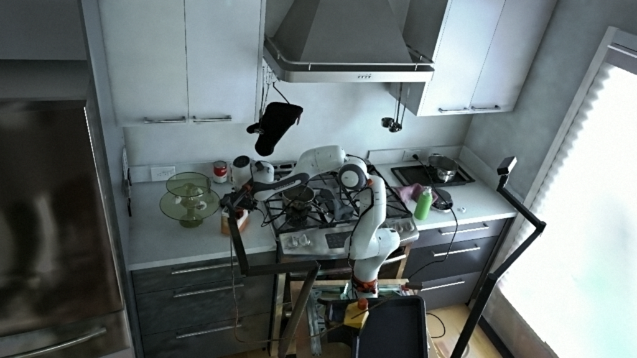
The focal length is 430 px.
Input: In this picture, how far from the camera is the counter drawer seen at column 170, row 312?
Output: ~2.15 m
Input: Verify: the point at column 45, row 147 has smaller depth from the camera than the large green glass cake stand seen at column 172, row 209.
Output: Yes
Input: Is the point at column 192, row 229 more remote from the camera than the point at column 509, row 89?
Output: No
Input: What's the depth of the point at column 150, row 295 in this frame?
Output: ~2.05 m
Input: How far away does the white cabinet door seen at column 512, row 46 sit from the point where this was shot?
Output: ~2.32 m
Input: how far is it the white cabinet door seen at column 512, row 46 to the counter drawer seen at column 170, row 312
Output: ~2.24 m
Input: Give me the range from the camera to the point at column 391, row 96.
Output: ~2.63 m
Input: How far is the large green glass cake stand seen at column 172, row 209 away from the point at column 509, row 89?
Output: ~1.95 m
